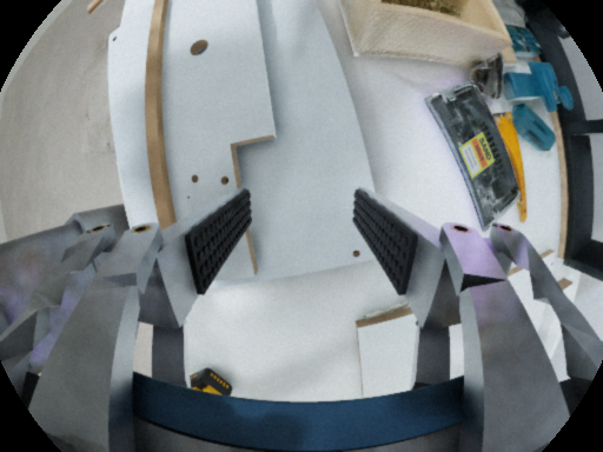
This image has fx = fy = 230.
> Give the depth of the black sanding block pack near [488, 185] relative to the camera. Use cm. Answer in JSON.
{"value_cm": 19.9}
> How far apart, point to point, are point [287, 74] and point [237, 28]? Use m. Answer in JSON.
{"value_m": 0.067}
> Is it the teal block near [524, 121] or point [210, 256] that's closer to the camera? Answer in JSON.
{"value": "point [210, 256]"}
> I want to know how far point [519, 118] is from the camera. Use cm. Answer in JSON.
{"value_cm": 16.9}
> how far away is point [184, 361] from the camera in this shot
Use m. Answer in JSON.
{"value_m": 0.041}
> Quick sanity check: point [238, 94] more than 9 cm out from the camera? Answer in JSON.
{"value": true}
